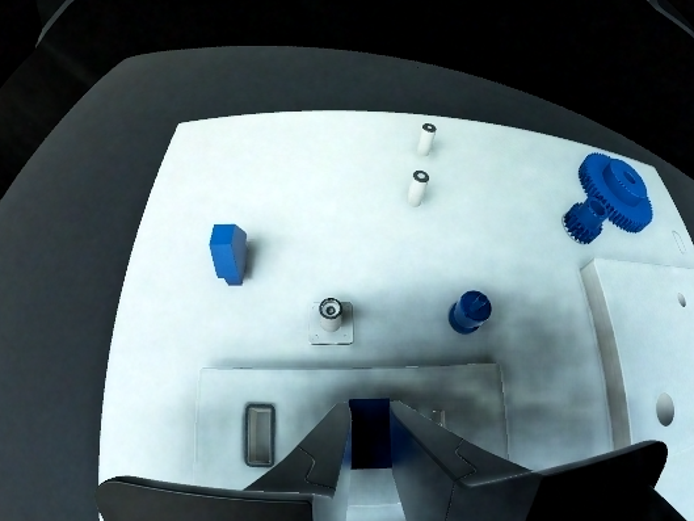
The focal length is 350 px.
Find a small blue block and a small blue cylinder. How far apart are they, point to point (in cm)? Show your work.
Small blue block: pixel (227, 263), depth ≈ 13.0 cm
Small blue cylinder: pixel (469, 306), depth ≈ 13.0 cm
Offset in the image plane ≈ 9.6 cm
Depth offset = 13.0 - 13.0 = 0.0 cm
Total distance = √(offset in the image plane² + depth offset²) = √(9.6² + 0.0²) = 9.6 cm
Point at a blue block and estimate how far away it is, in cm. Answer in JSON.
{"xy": [371, 436], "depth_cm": 9.6}
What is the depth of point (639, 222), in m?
0.159
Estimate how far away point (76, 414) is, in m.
0.127
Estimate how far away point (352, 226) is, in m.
0.159
